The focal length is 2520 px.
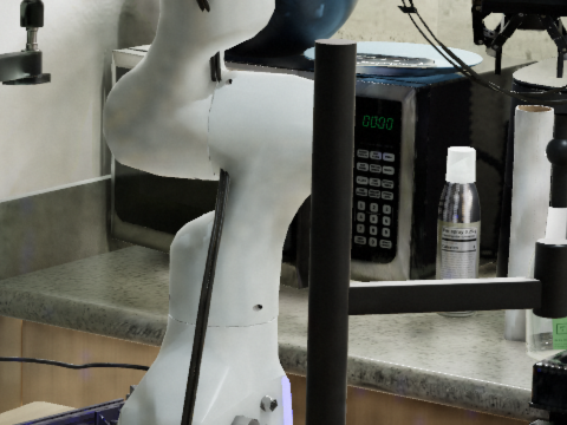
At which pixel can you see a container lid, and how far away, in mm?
[369, 60], 3126 mm

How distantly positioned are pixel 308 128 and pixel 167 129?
14.3 centimetres

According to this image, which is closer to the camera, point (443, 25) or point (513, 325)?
point (513, 325)

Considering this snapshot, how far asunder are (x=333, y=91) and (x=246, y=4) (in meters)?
0.357

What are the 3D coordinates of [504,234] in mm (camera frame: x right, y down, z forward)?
(279, 28, 3173)

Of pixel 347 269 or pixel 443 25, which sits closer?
pixel 347 269

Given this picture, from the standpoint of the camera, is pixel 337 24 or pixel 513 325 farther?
pixel 337 24

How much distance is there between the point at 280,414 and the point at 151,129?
317 mm

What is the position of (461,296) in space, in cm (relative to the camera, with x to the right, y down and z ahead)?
(15.2, 7.2, 215.1)

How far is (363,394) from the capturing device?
2.966 meters

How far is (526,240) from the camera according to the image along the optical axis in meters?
2.989

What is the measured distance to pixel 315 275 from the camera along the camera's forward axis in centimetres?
211.7

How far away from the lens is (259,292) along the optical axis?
2.506 m

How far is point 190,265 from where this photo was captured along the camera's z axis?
2499mm

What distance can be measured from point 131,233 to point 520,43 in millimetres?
587

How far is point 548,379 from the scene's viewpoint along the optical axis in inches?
105.08

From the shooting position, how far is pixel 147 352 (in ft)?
10.310

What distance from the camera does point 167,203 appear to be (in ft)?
10.914
